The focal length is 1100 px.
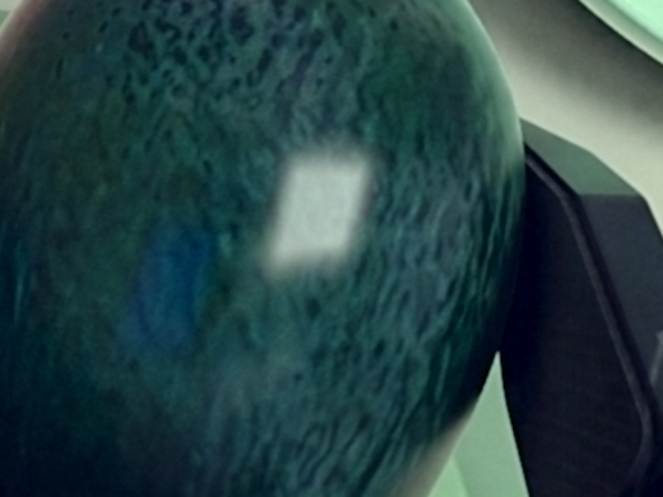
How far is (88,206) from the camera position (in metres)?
0.08

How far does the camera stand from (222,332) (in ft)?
0.28

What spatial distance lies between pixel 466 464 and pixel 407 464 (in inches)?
3.39

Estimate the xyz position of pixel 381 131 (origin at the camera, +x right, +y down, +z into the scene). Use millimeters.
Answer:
(4, -9, 87)

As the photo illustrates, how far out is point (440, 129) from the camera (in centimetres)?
9.1

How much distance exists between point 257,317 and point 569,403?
30 mm

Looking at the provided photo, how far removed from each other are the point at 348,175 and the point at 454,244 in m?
0.01

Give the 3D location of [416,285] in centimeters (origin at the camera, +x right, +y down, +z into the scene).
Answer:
(0.7, 0.3, 9.0)

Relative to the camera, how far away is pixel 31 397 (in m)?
0.09

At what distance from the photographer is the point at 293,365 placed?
86mm

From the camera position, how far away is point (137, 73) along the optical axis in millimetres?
85

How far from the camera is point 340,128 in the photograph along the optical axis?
0.09 metres

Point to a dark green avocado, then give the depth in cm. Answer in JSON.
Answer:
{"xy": [152, 314], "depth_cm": 8.4}

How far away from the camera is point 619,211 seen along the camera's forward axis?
9.7 cm
